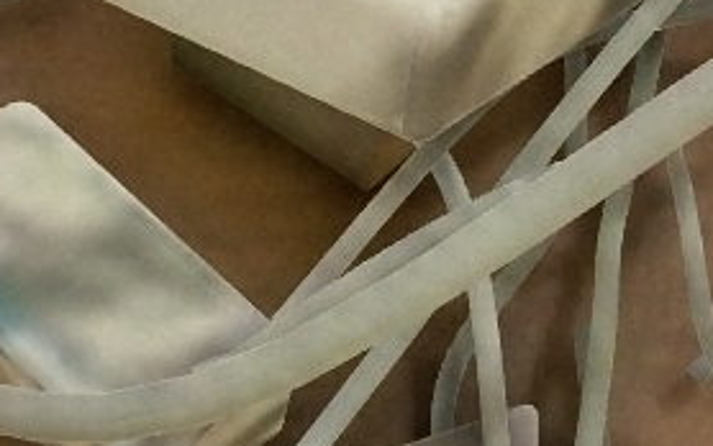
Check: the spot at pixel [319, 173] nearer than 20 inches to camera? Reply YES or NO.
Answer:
YES
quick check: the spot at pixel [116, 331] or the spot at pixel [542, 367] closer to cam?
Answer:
The spot at pixel [116, 331]
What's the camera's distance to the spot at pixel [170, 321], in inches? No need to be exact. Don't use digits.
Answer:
Ten inches
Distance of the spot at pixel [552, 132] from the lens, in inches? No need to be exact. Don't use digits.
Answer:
Eleven inches
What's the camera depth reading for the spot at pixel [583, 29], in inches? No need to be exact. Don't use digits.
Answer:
Eleven inches
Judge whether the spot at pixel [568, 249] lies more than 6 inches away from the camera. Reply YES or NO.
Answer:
YES
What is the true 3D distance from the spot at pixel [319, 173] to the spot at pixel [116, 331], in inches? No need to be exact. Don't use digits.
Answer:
Three inches
